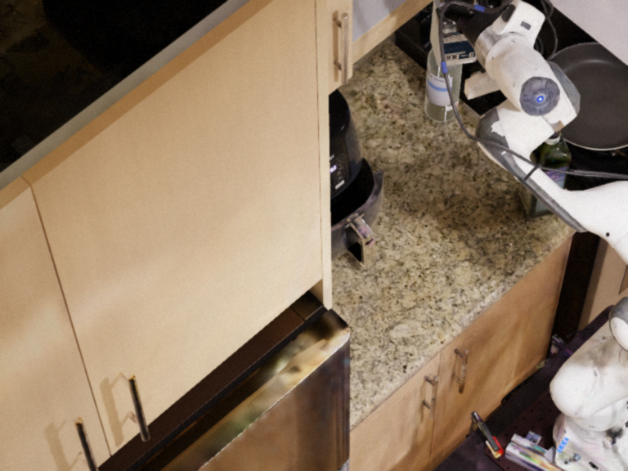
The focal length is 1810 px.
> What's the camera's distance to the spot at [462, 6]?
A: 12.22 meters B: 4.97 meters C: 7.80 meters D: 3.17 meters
D
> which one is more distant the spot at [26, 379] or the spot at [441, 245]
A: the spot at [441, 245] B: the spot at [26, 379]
A
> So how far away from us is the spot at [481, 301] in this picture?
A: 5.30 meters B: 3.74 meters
B
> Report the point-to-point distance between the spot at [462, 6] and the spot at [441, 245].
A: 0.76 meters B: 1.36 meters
A
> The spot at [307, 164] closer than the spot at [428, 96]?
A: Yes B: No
A
